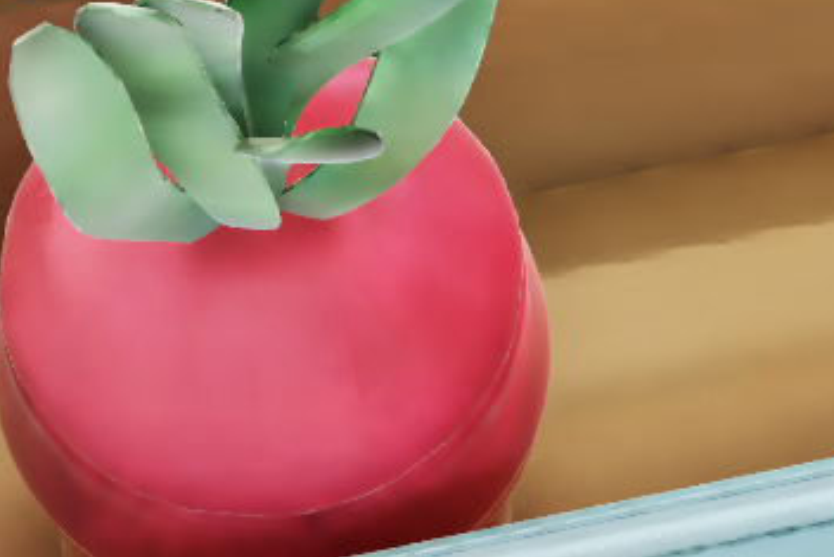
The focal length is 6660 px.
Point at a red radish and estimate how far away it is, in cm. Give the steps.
Location: (349, 299)
Endpoints: (2, 248), (514, 207)
Size in pixels = sqrt((514 - 2)^2 + (248 - 207)^2) = 514 px
Real size: about 4.6 cm
Depth = focal length * real size / size in pixels = 6660 * 4.6 / 514 = 59.6 cm
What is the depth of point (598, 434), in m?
0.647
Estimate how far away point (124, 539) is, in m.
0.602
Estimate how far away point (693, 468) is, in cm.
64.5
